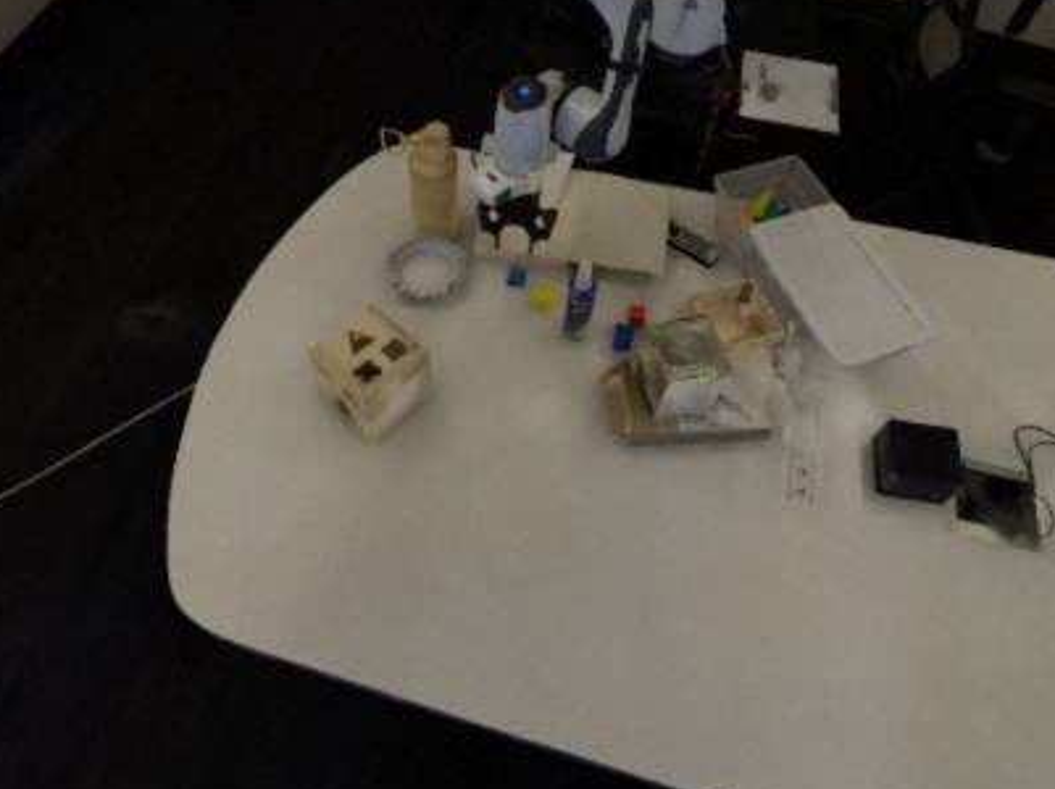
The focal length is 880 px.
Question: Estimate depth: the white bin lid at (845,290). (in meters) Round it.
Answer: 1.6 metres

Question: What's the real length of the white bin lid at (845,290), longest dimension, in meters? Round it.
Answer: 0.3 metres

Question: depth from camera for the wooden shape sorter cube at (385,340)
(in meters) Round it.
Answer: 1.4 metres

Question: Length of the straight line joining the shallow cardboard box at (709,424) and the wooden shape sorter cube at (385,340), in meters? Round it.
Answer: 0.6 metres

